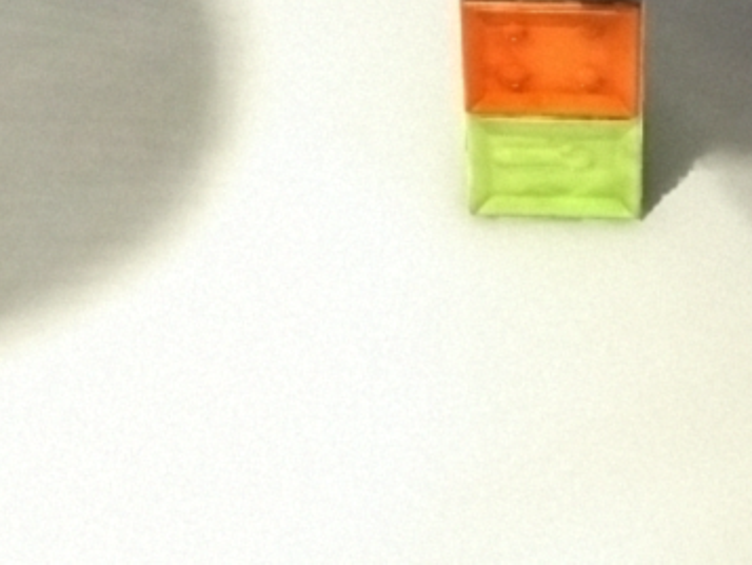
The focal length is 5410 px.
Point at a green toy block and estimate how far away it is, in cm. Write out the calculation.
Pixel: (601, 161)
Edges: (466, 141), (642, 141)
Apparent span = 642 − 466 = 176 px
Actual span ≈ 5.4 cm
Depth = focal length × actual span ÷ apparent span = 5410 × 5.4 ÷ 176 = 166.0 cm
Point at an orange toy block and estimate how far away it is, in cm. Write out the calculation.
Pixel: (519, 70)
Edges: (461, 48), (642, 55)
Apparent span = √((642 − 461)² + (55 − 48)²) = 181 px
Actual span ≈ 5.4 cm
Depth = focal length × actual span ÷ apparent span = 5410 × 5.4 ÷ 181 = 161.4 cm
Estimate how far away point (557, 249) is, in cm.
167.6
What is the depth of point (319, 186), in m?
1.697
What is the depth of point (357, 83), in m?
1.723
